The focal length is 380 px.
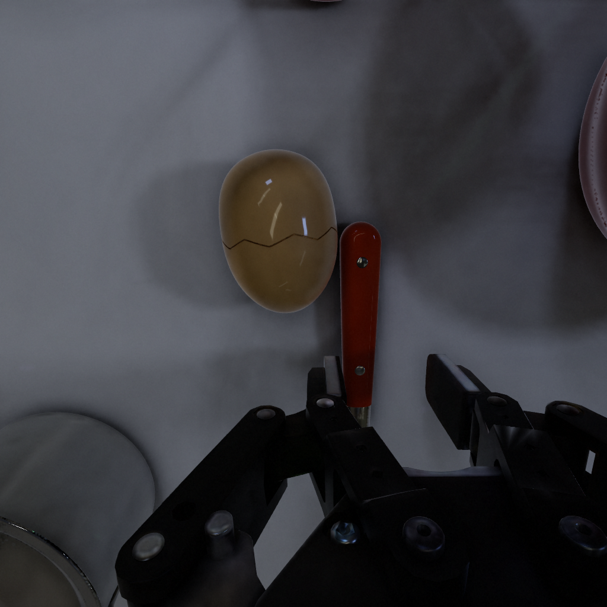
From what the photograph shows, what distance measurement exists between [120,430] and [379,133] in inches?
7.45

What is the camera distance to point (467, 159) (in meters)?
0.163

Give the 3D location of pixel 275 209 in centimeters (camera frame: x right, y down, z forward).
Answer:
(-0.9, -3.1, 12.4)

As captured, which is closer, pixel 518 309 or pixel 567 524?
pixel 567 524

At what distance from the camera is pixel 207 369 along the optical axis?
0.608ft

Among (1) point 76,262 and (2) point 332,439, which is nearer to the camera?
(2) point 332,439

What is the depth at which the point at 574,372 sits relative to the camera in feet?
0.623

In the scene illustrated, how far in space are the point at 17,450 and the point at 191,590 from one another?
13.2 centimetres

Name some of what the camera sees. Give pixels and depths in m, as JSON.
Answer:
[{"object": "red handled fork", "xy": [358, 259], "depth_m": 0.159}, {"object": "brown egg", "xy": [269, 204], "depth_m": 0.123}]

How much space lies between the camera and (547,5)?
149 millimetres

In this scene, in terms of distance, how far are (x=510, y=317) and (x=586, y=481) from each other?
88mm

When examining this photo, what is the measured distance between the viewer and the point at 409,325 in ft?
0.596

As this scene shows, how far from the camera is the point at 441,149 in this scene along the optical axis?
0.162 meters

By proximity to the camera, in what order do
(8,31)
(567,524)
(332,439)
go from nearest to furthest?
(567,524) < (332,439) < (8,31)

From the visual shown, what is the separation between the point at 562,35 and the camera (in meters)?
0.151

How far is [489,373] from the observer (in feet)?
0.621

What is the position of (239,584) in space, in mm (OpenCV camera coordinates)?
(-12, 51, 69)

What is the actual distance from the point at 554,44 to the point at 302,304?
14.7 centimetres
